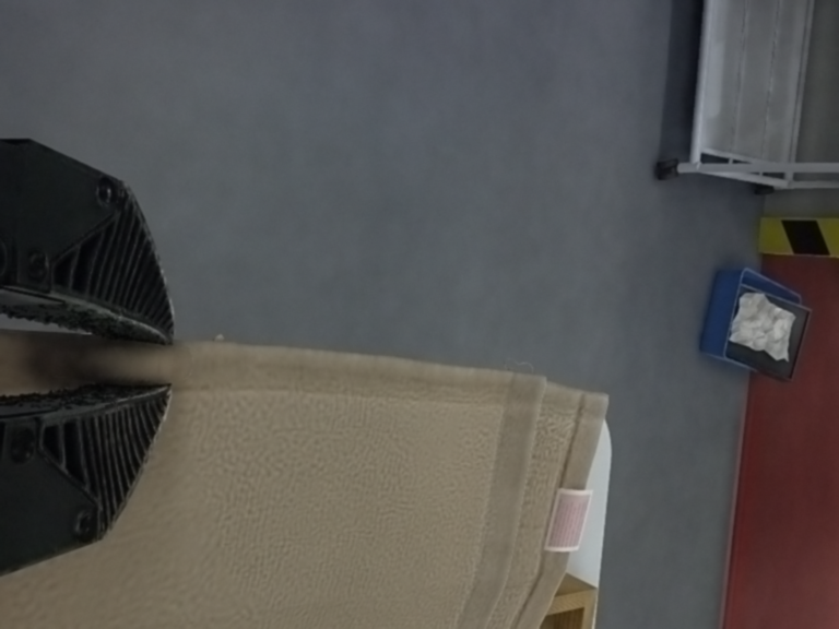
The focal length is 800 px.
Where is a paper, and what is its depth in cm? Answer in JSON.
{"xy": [757, 332], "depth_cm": 184.3}
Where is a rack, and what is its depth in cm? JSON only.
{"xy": [752, 121], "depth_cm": 175.2}
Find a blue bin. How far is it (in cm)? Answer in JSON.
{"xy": [719, 324], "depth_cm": 182.8}
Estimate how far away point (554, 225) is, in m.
1.526
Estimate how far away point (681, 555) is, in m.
1.914
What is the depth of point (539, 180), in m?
1.488
